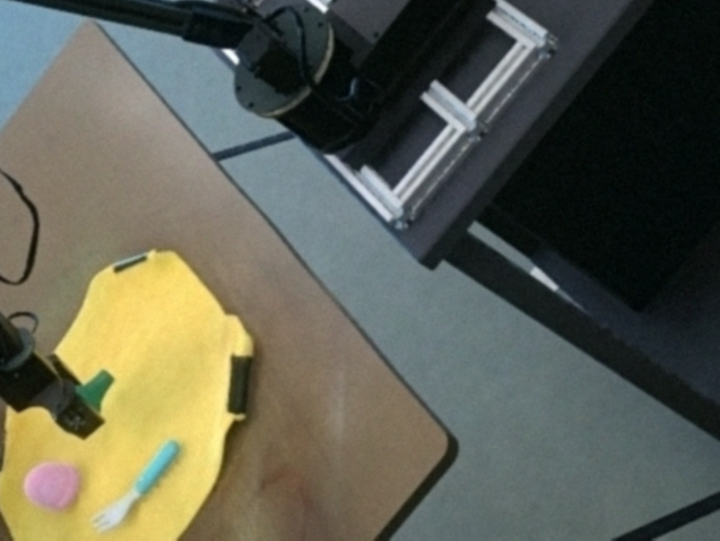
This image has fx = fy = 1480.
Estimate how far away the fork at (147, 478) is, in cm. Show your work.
Real span ≈ 9.5 cm
Edges: (101, 525), (179, 447)
Span in pixels = √((179 - 101)² + (525 - 447)²) = 110 px
Depth = focal length × real span / span in pixels = 1480 × 9.5 / 110 = 127.8 cm
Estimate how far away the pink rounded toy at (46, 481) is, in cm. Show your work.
Real span ≈ 4.7 cm
Edges: (27, 474), (76, 493)
Span in pixels = √((76 - 27)² + (493 - 474)²) = 53 px
Depth = focal length × real span / span in pixels = 1480 × 4.7 / 53 = 131.2 cm
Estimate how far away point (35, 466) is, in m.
1.372
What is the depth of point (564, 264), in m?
1.814
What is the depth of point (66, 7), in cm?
106.6
